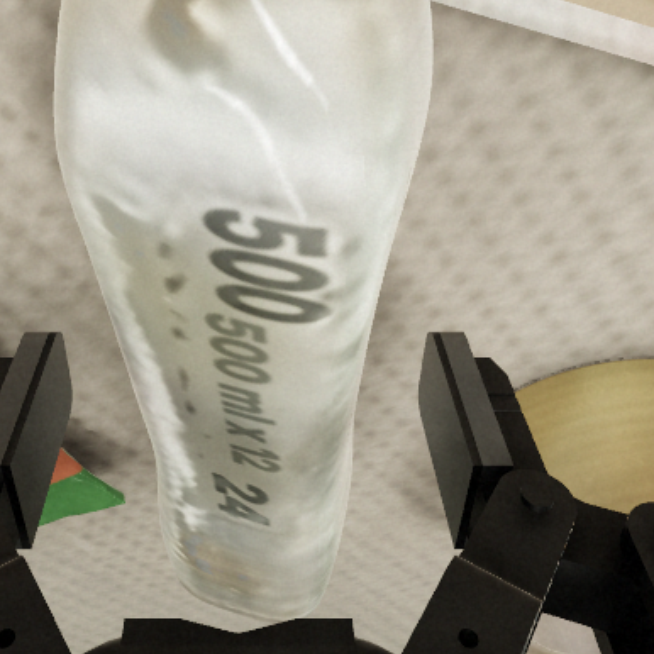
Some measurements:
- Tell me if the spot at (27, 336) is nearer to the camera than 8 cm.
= No.
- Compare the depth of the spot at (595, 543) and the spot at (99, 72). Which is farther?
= spot at (595, 543)
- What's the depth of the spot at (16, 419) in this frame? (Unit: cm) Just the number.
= 13.1
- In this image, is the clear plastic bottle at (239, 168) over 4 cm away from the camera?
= Yes.
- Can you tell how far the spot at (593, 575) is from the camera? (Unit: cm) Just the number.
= 12.3
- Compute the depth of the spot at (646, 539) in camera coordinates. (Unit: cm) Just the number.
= 12.0
